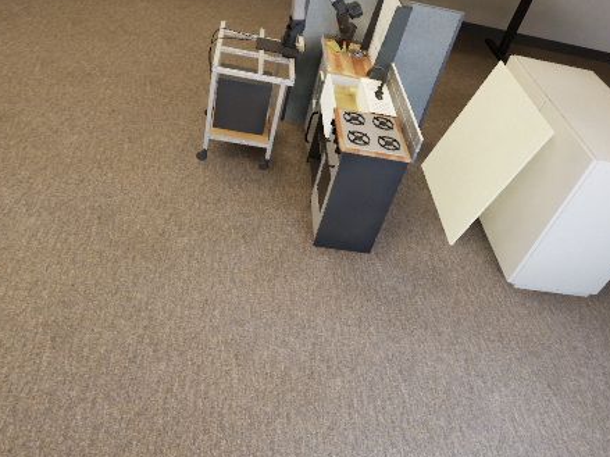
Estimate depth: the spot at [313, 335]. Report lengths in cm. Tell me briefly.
About 196 cm from the camera.

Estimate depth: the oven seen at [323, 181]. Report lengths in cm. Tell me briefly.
About 231 cm from the camera.

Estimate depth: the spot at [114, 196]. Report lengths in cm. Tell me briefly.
About 227 cm from the camera.

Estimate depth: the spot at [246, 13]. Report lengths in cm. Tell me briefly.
About 414 cm from the camera.

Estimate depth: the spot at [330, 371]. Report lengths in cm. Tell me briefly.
About 186 cm from the camera.

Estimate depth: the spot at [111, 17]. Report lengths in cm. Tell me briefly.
About 355 cm from the camera.

